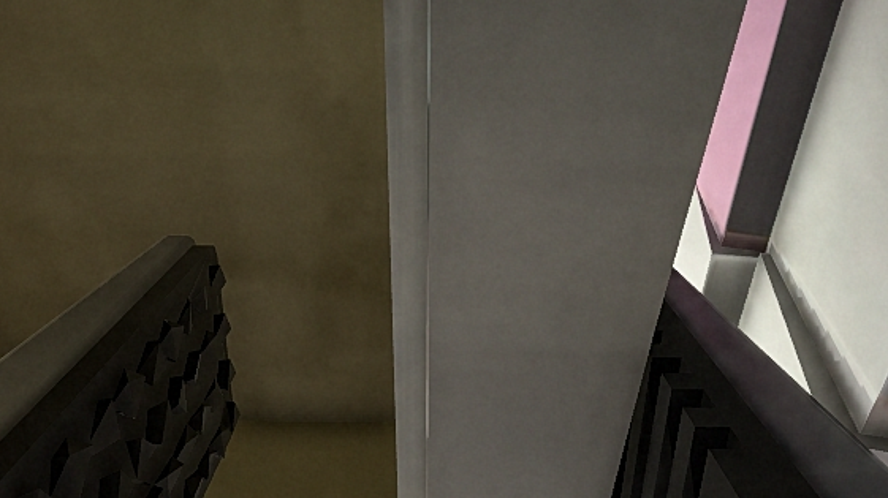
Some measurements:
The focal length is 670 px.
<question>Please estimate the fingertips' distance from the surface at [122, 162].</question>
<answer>Around 3.6 in, I'd say.</answer>
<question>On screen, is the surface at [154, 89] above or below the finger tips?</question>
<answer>The surface at [154, 89] appears above the finger tips in the picture.</answer>
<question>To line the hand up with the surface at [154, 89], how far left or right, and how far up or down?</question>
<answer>2.0 in to the left and 0.7 in up, roughly.</answer>
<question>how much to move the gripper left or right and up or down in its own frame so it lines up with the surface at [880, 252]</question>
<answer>To center the surface at [880, 252] on the tool axis, the gripper moves 4.6 in to the right and 1.0 in down.</answer>
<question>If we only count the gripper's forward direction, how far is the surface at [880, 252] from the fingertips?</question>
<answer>3.8 in ahead.</answer>
